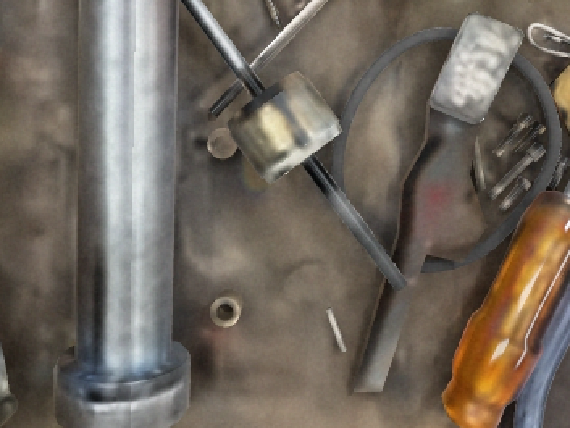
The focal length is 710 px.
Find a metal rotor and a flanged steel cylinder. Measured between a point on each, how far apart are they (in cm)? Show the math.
Metal rotor: at (273, 112), depth: about 25.8 cm
Flanged steel cylinder: at (117, 33), depth: about 24.2 cm
Difference across the image: about 5.9 cm
Depth difference = 25.8 - 24.2 = 1.6 cm
Straight-line distance = sqrt(difference across the image^2 + depth difference^2) = sqrt(5.9^2 + 1.6^2) = 6.1 cm
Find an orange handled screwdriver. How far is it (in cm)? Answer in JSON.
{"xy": [554, 254], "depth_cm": 27.3}
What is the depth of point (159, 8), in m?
0.25
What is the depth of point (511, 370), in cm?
27.2
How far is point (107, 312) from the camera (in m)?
0.25
